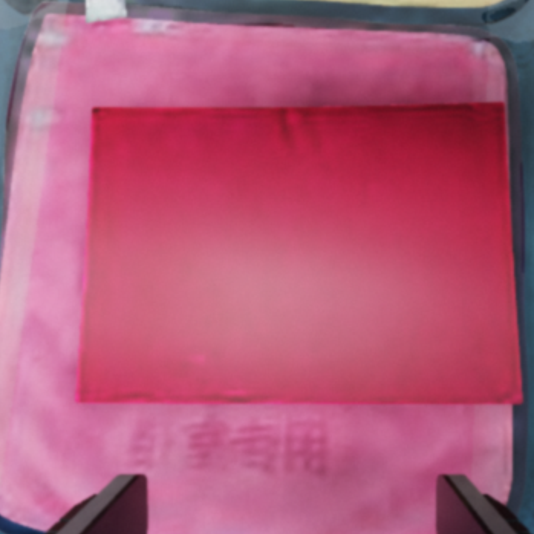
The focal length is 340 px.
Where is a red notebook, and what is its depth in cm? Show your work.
Position in the image: (195, 208)
Edges: (84, 252), (512, 252)
Span in the image = 512 - 84 = 428 px
Actual span: about 22.0 cm
Distance = focal length * actual span / span in the image = 340 * 22.0 / 428 = 17.5 cm
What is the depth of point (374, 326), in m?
0.17
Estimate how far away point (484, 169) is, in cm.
17.6
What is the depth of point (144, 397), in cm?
16.6
